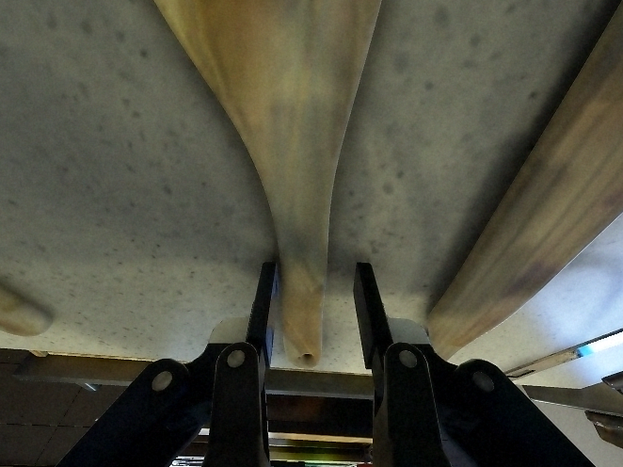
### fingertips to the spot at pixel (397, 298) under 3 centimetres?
no

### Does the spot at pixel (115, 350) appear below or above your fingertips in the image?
below

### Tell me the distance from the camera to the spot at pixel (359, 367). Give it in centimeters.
about 20.2 centimetres

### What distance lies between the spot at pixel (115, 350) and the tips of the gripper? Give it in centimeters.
about 17.4 centimetres

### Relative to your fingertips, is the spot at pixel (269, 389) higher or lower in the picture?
lower

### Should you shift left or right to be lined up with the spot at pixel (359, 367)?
right

